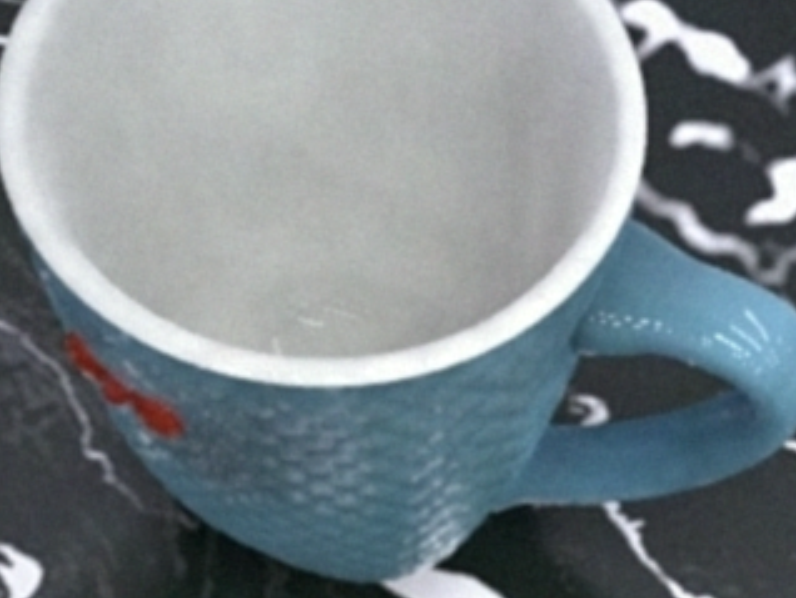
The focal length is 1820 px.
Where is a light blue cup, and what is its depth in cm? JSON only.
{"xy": [286, 176], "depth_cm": 30.8}
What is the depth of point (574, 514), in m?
0.333
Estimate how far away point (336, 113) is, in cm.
29.7
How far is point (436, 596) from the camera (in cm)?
32.3
